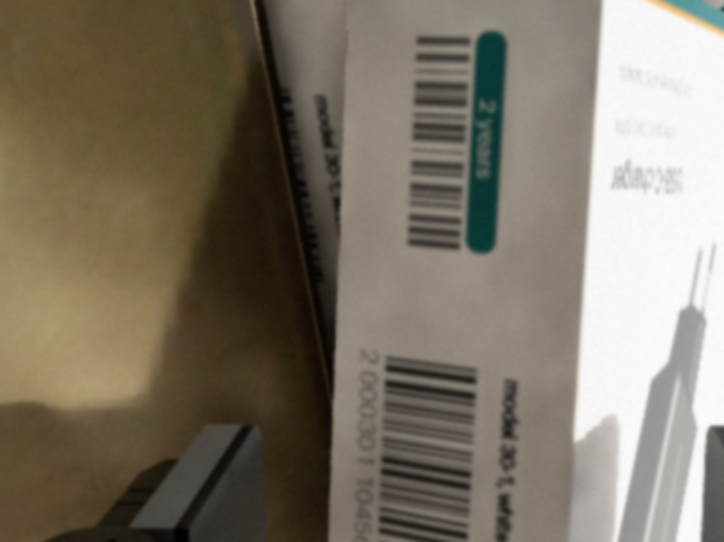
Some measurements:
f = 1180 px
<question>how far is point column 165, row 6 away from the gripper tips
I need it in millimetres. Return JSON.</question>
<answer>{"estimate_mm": 79}</answer>
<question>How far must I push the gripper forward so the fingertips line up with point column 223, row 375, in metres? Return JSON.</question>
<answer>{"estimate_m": 0.023}</answer>
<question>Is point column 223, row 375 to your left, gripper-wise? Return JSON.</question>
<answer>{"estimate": true}</answer>
